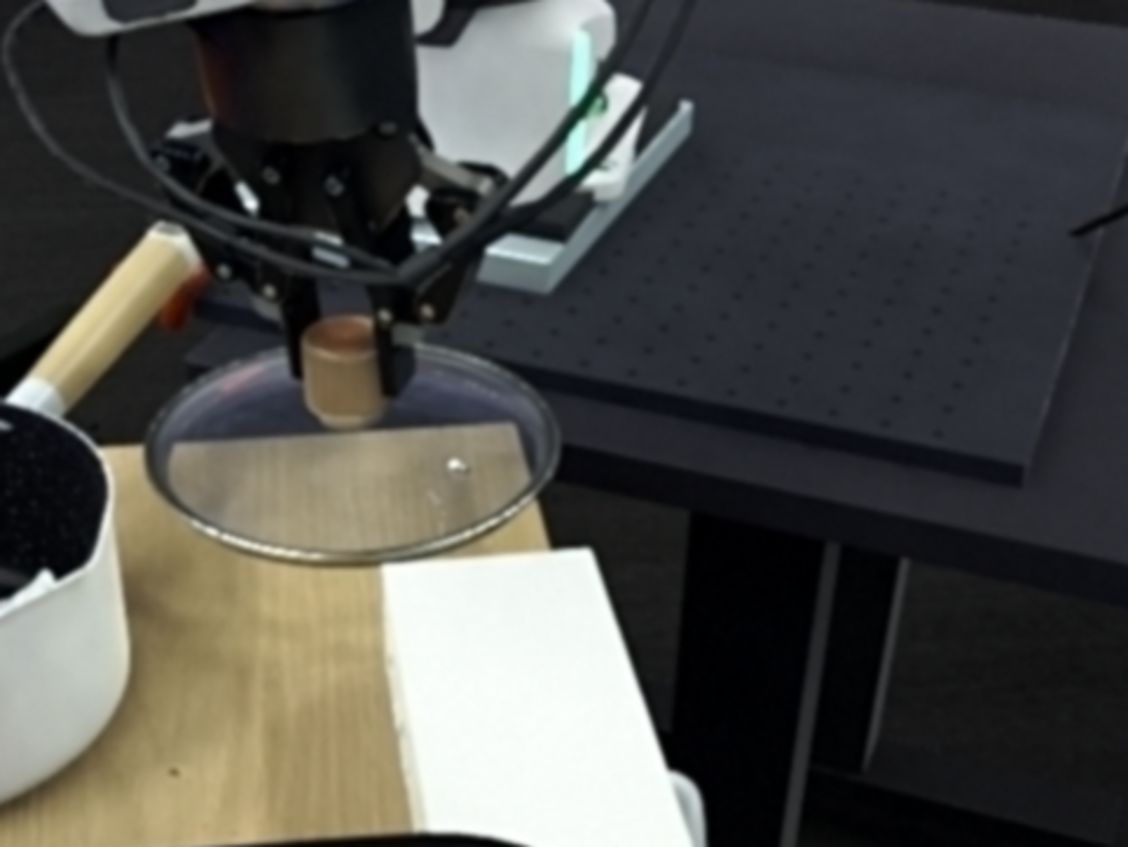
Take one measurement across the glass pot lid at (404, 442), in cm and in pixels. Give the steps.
True size: about 17.1 cm
Opposite edges: (143, 442), (559, 442)
Size in the image = 559 - 143 = 416 px
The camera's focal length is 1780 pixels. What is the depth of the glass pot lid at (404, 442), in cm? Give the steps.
Depth = focal length * true size / size in the image = 1780 * 17.1 / 416 = 73.2 cm
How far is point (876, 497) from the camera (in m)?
0.79
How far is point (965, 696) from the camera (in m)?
1.83
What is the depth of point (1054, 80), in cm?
120.3
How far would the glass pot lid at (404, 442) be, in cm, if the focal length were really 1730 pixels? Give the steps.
Depth = focal length * true size / size in the image = 1730 * 17.1 / 416 = 71.1 cm
